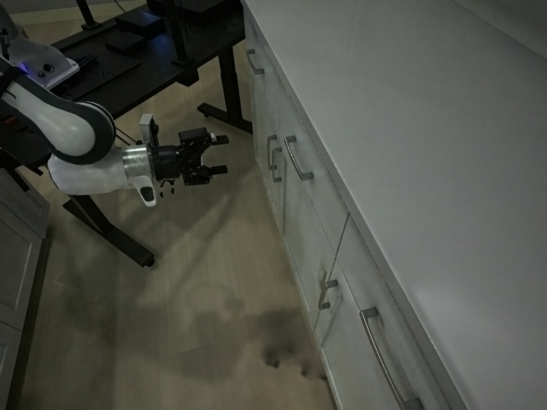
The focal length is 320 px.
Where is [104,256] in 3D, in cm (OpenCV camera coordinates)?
(-80.3, 24.5, 150.3)

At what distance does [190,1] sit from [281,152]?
82.9 cm

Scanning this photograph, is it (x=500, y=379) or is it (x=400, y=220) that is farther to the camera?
(x=400, y=220)

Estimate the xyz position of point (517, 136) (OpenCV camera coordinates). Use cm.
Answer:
(46.0, -12.8, 59.6)

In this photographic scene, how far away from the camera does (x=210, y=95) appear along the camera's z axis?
2314 mm

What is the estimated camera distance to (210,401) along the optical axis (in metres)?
1.135

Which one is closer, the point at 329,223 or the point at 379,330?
the point at 379,330

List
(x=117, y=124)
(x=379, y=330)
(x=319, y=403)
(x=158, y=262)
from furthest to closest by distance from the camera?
(x=117, y=124), (x=158, y=262), (x=319, y=403), (x=379, y=330)

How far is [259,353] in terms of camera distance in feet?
4.042

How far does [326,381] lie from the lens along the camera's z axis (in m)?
1.170

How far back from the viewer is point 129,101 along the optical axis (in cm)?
98.5

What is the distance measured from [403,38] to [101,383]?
1519 millimetres

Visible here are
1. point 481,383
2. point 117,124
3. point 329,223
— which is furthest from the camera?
point 117,124

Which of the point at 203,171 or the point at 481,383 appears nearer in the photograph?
the point at 481,383

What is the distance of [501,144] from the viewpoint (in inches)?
22.93

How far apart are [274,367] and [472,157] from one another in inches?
39.76

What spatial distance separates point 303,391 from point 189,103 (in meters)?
1.925

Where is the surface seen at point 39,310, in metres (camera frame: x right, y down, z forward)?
(-0.996, 0.451, 1.345)

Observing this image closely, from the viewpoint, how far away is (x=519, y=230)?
46.7 centimetres

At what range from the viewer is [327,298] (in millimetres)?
862

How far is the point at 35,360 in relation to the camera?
4.018 ft

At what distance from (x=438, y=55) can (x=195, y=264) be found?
4.007 feet

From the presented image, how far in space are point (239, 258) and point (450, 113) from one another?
108.6 centimetres
